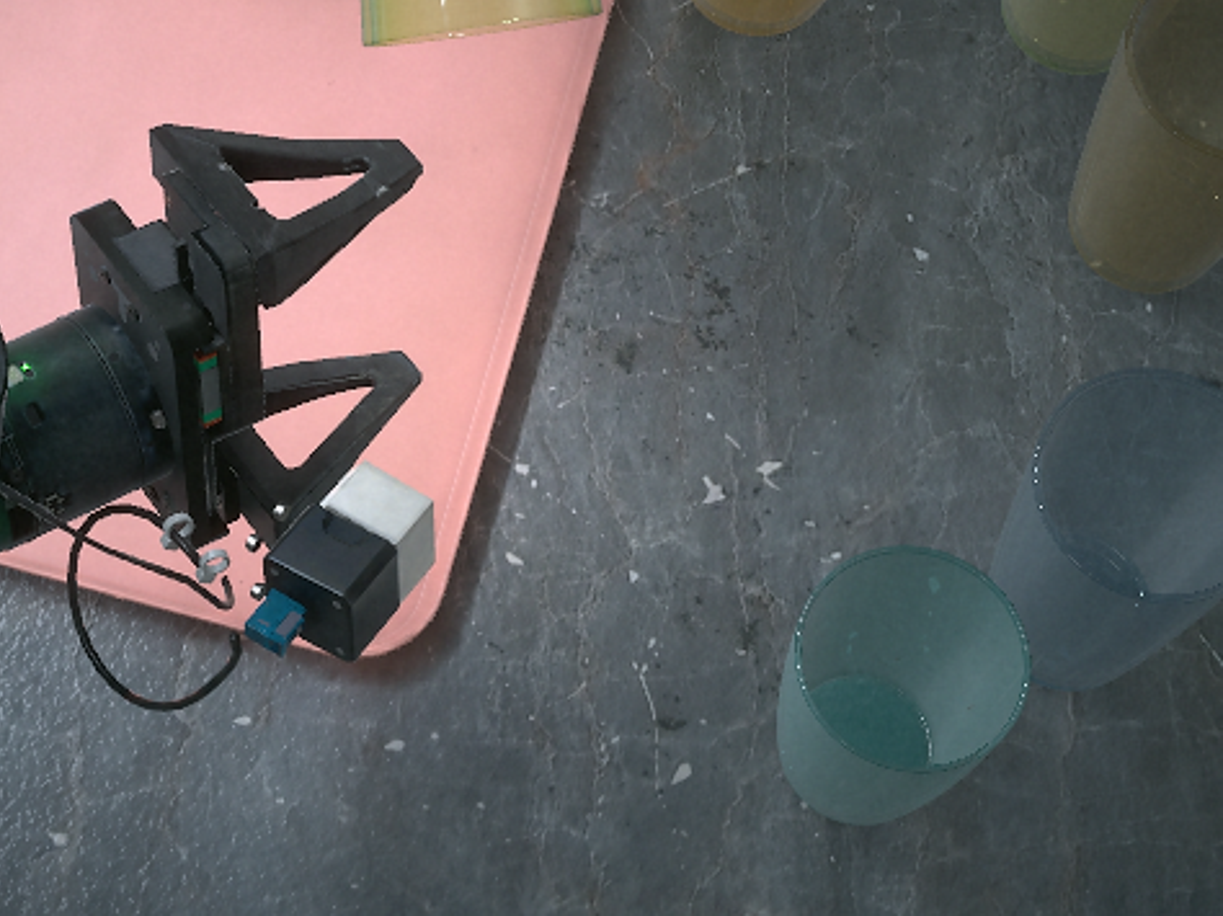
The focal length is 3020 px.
The width of the teal glass at pixel column 860, row 741 is 81 mm.
The teal glass at pixel column 860, row 741 has a depth from the camera of 1113 mm.
